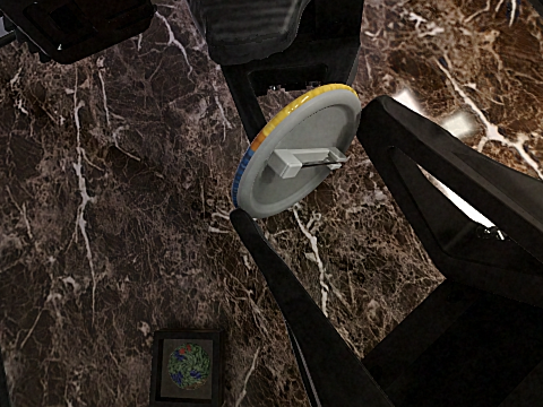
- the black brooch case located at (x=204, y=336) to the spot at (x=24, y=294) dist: 23.3 cm
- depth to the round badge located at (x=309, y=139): 7.8 cm
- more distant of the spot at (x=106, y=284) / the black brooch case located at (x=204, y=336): the spot at (x=106, y=284)
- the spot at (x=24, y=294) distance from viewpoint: 35.9 cm
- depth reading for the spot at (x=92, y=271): 35.1 cm
